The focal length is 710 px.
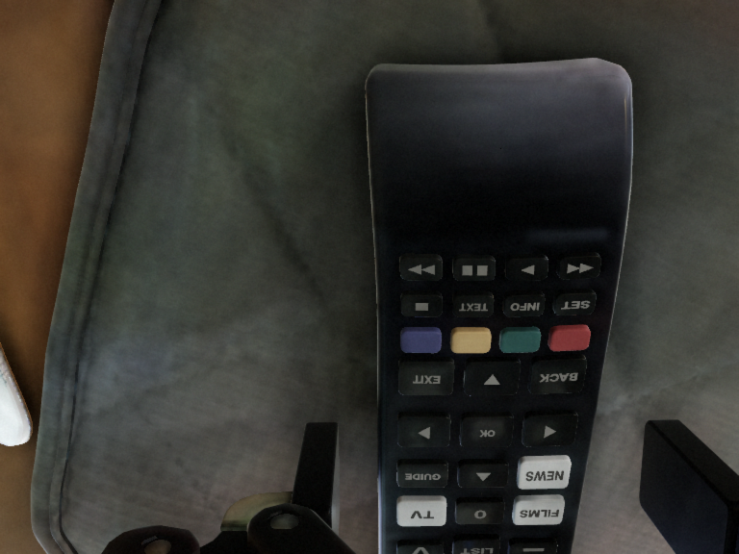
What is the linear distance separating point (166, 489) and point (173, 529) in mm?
70

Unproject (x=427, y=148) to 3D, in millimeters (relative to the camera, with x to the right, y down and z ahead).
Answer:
(9, -21, 114)

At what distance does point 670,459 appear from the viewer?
0.14m

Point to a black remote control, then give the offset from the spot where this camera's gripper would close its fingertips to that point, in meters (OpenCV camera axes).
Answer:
(433, 319), offset (-0.016, -0.032, -0.039)

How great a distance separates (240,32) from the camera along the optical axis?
0.13m

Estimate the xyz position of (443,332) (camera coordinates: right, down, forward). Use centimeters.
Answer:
(1.3, 1.0, 12.8)

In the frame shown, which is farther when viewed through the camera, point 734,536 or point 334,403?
point 334,403

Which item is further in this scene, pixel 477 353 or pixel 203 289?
pixel 203 289

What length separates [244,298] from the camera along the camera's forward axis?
0.500 feet

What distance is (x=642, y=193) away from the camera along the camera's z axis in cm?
14.3

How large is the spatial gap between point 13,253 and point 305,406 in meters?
0.07

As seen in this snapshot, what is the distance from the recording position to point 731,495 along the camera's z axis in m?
0.12

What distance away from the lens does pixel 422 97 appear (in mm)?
114

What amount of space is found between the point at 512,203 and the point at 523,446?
0.172 ft

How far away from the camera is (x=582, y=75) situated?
11.4 cm

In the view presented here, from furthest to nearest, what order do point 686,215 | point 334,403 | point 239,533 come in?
point 334,403
point 686,215
point 239,533

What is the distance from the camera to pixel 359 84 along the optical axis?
13.1 centimetres
